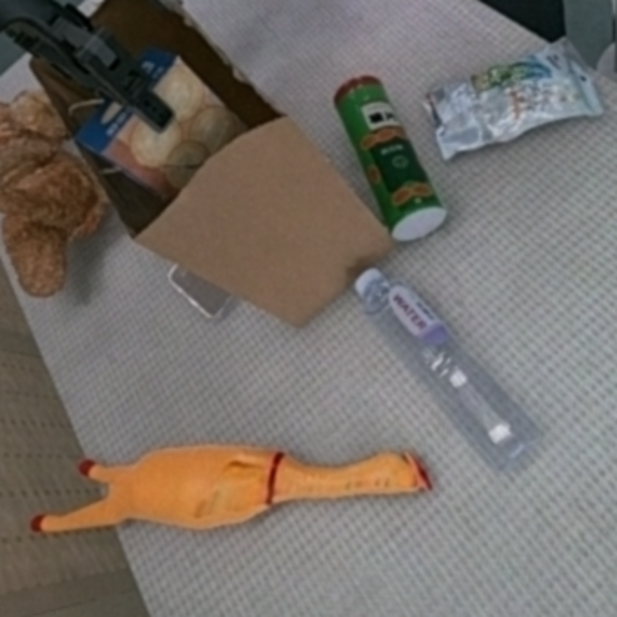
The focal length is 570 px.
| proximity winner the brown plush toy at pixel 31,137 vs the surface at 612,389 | the surface at 612,389 |
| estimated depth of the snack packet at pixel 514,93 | 23.5 inches |
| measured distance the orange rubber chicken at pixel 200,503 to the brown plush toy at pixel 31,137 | 23.7 inches |
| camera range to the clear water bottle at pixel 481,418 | 19.9 inches |
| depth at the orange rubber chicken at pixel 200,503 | 23.6 inches |
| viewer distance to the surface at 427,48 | 27.4 inches |
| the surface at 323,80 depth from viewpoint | 29.9 inches |
